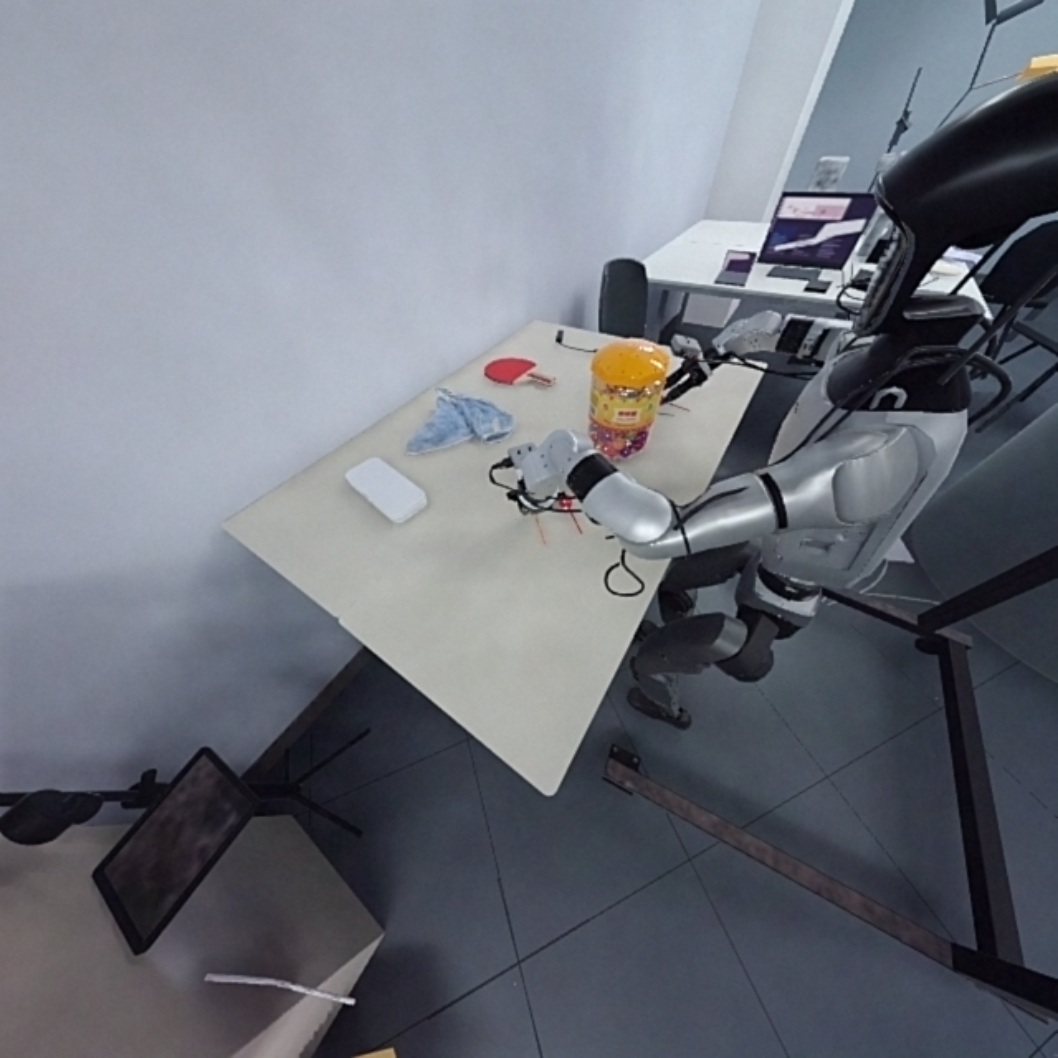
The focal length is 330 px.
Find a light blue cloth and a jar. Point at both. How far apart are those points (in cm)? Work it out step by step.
Light blue cloth: at (453, 428), depth ≈ 83.7 cm
Jar: at (622, 437), depth ≈ 70.1 cm
Offset across the image ≈ 39.1 cm
Depth offset = 83.7 − 70.1 = 13.6 cm
Distance = √(offset across the image² + depth offset²) = √(39.1² + 13.6²) = 41.4 cm
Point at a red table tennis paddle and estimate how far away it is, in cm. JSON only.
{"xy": [509, 376], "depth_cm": 100.3}
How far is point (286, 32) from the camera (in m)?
0.52
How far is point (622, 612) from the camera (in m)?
0.53
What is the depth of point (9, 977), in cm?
36.6
